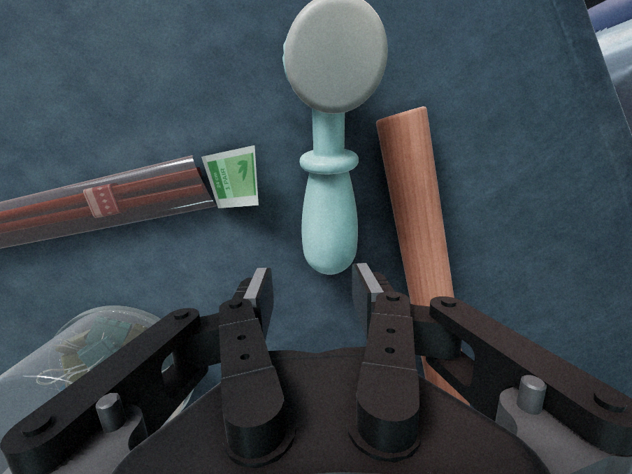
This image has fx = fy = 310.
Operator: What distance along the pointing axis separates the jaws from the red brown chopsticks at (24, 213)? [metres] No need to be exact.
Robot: 0.03
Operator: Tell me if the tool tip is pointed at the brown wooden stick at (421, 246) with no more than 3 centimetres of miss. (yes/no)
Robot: no
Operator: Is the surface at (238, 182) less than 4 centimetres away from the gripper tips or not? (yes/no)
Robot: no
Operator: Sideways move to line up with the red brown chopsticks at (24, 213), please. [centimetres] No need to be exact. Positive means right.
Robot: -17
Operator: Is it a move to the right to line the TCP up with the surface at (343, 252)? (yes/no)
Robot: yes
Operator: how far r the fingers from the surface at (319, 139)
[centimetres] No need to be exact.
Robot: 7
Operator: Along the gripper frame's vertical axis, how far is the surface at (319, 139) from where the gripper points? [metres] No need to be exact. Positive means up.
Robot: 0.07
